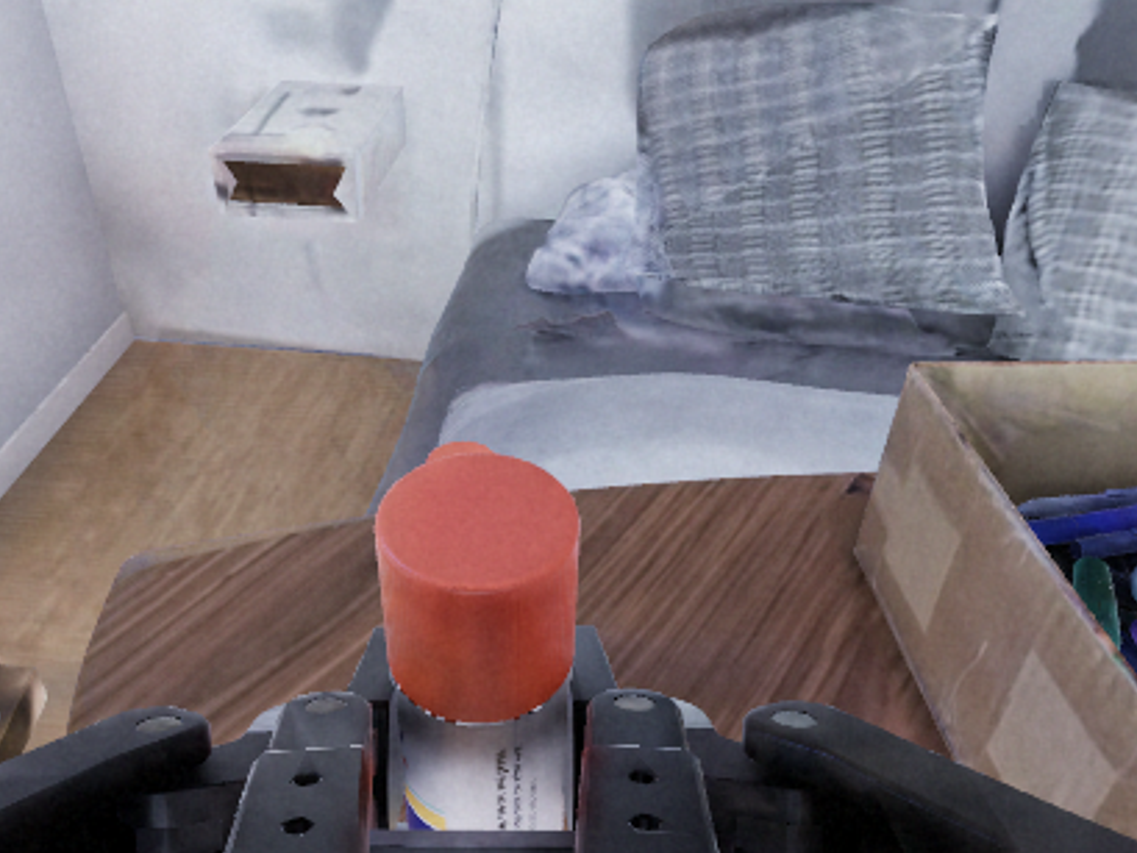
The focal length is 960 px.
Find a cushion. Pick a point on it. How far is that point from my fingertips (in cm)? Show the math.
Where the fingertips would meet: at (484, 686), depth ~ 16.7 cm
Cushion: at (882, 148), depth ~ 134.3 cm
Forward = object depth - fingertip depth = 134.3 - 16.7 = 117.6 cm
Right of the fingertips ~ 54.0 cm
Down from the fingertips ~ -39.7 cm
Total distance = sqrt(forward**2 + right**2 + down**2) = sqrt(117.6**2 + 54.0**2 + (-39.7)**2) = 135.4 cm
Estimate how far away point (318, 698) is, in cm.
12.4
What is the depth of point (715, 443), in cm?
96.7
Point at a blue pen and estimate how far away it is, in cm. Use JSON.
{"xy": [1074, 529], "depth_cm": 39.9}
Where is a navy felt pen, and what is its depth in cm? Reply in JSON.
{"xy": [1130, 543], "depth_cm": 39.5}
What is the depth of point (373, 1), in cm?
193.5
